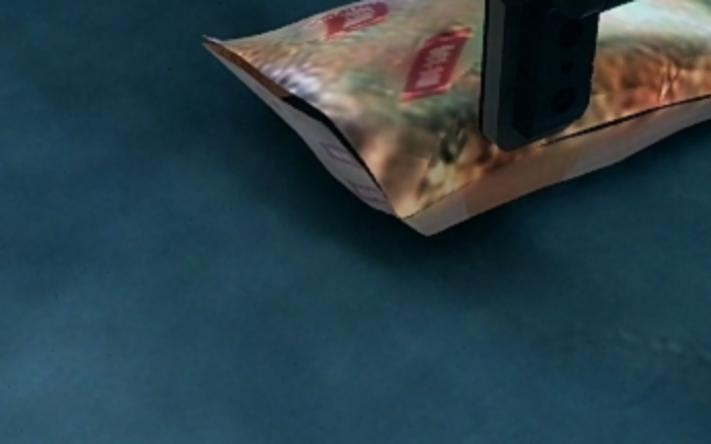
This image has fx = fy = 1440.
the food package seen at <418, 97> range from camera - 31.8 cm
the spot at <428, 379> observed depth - 29.9 cm
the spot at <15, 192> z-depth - 34.8 cm
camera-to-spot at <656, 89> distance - 33.6 cm
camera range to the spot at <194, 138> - 36.3 cm
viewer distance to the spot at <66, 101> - 37.6 cm
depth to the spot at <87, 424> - 29.0 cm
